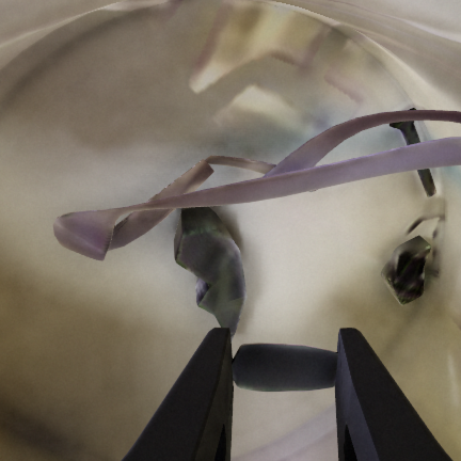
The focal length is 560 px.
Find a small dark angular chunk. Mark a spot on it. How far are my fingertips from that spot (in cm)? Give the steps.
Where the fingertips would meet: at (284, 352), depth: about 9.7 cm
Small dark angular chunk: at (411, 284), depth: about 14.4 cm
Ahead = object depth - fingertip depth = 14.4 - 9.7 = 4.7 cm
Right of the fingertips: about 3.3 cm
Down from the fingertips: about -0.7 cm
Total distance = sqrt(ahead^2 + right^2 + down^2) = sqrt(4.7^2 + 3.3^2 + (-0.7)^2) = 5.8 cm
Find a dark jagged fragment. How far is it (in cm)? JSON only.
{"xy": [196, 239], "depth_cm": 12.3}
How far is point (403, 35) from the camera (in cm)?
8.8
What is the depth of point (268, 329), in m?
0.147
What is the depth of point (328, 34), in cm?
11.9
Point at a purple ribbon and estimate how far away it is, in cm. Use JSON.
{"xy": [97, 239], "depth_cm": 9.1}
